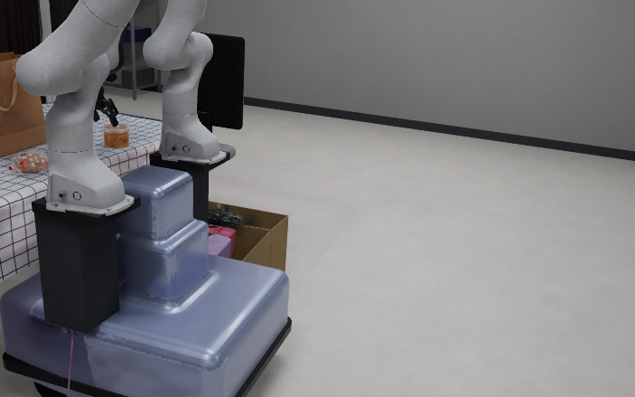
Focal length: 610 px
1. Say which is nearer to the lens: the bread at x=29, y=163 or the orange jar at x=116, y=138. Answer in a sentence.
The bread is nearer.
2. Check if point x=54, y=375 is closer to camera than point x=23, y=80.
No
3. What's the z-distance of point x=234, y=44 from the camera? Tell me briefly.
About 2.96 m.
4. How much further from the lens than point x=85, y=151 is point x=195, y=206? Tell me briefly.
Approximately 0.54 m.
